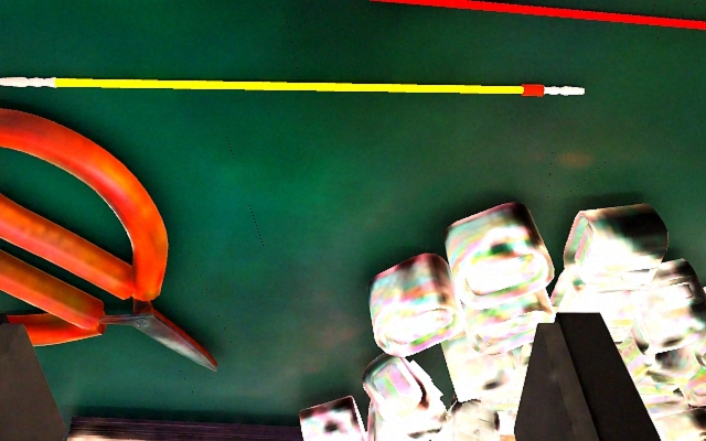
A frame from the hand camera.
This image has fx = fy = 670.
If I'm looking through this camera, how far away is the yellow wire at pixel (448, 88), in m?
~0.179 meters.
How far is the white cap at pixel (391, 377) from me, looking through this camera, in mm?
~258 millimeters.
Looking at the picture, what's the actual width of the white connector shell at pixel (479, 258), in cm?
~2.9 centimeters.
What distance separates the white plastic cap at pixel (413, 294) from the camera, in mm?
~217 millimeters.
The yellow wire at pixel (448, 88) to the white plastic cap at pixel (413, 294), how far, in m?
~0.070 meters.
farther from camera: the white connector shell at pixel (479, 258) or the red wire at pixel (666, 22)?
The white connector shell.
